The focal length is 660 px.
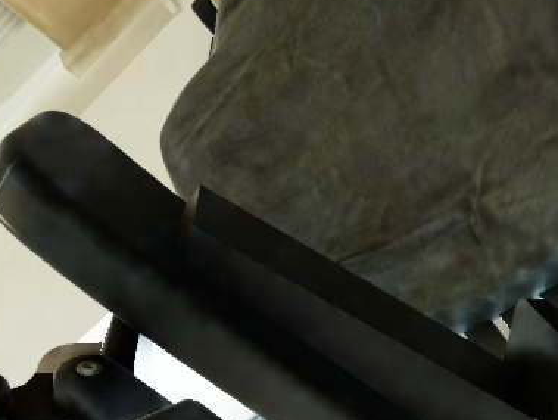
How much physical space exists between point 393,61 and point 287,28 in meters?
0.091

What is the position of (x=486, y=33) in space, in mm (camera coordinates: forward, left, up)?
(397, -118, 101)

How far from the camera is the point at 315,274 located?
0.488 ft

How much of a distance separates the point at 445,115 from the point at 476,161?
0.039 m

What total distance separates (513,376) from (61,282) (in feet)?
3.590

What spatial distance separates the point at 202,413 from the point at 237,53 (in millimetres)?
458

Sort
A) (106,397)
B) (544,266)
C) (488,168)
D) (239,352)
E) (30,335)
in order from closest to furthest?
(106,397), (239,352), (544,266), (488,168), (30,335)

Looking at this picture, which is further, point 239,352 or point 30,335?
point 30,335

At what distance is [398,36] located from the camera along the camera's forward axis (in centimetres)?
45.1

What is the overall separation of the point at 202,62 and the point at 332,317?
1134 millimetres

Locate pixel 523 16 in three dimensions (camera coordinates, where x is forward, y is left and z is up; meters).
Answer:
(0.368, -0.128, 0.101)

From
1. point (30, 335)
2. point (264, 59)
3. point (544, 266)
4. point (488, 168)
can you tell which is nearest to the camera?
point (544, 266)

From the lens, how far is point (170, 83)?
4.120 ft

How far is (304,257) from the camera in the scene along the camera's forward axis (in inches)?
6.10

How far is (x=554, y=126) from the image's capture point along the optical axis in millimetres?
350

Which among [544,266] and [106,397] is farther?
[544,266]

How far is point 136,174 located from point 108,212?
30 millimetres

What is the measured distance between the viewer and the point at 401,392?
0.146 m

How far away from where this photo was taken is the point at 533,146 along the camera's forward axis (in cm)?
36.6

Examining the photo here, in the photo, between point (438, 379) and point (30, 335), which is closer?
point (438, 379)

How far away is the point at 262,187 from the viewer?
0.510 metres

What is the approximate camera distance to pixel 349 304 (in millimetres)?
145

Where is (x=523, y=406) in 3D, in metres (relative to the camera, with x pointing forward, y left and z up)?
(0.153, -0.055, -0.044)
